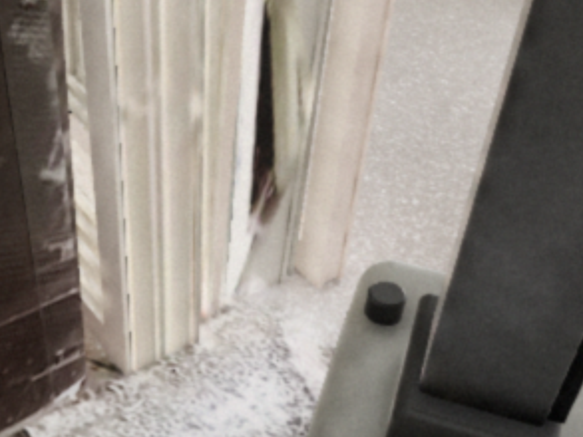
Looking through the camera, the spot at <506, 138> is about 546 mm away.
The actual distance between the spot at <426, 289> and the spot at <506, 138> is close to 401 mm.
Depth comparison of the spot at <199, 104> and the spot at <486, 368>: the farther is the spot at <199, 104>.
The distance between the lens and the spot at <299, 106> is 1012 mm.
